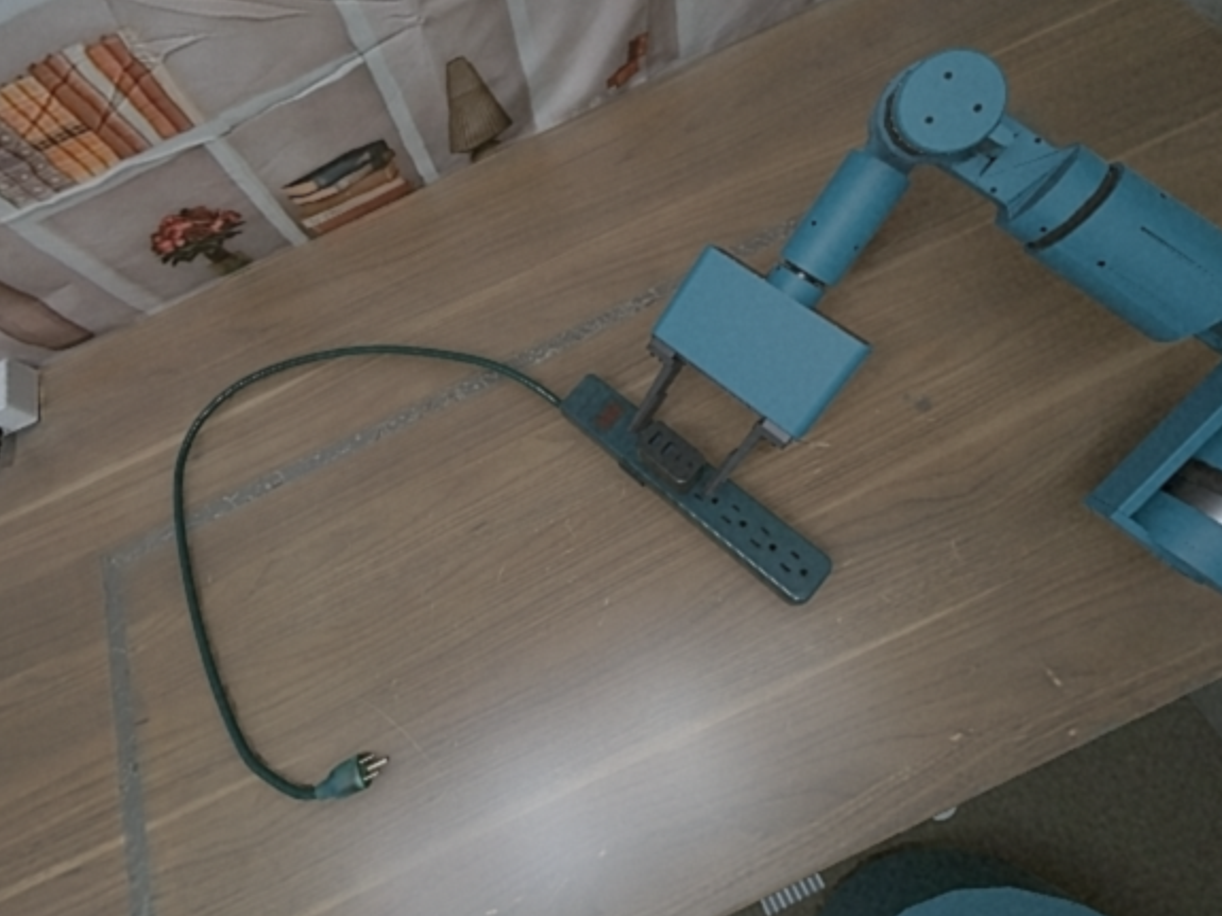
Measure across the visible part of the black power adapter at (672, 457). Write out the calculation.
True size ≈ 5.9 cm
Edge pixels: (642, 433), (699, 480)
Size in pixels = sqrt((699 - 642)^2 + (480 - 433)^2) = 74 px
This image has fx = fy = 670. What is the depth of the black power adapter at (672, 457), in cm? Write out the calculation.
Depth = focal length * true size / size in pixels = 670 * 5.9 / 74 = 53.4 cm
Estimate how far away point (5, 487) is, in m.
0.738
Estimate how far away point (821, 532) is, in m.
0.570
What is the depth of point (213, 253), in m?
0.760
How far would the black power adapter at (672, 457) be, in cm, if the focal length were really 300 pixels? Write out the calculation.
Depth = focal length * true size / size in pixels = 300 * 5.9 / 74 = 23.9 cm
